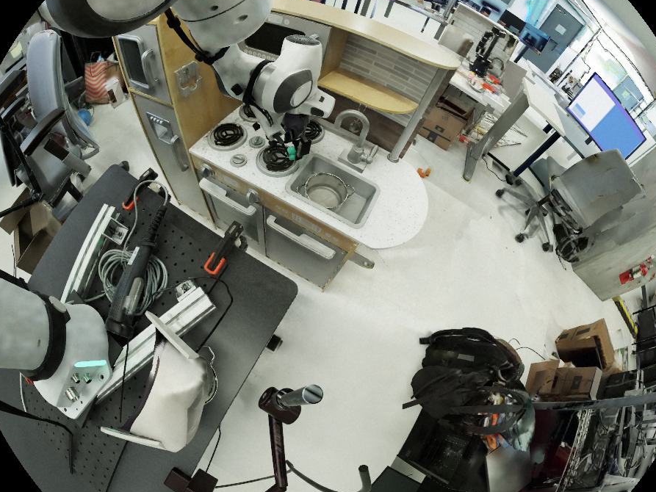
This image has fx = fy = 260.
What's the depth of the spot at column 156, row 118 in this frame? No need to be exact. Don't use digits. twenty-six inches
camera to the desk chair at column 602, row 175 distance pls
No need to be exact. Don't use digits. forty inches
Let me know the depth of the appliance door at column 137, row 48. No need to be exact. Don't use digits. seventeen inches
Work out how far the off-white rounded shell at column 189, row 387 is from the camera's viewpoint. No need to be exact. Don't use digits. ten inches
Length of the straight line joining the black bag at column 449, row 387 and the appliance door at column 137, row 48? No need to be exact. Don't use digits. fifty-seven inches
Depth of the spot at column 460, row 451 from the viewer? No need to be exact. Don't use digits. twenty-seven inches
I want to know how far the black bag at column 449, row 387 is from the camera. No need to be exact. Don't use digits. thirty-two inches
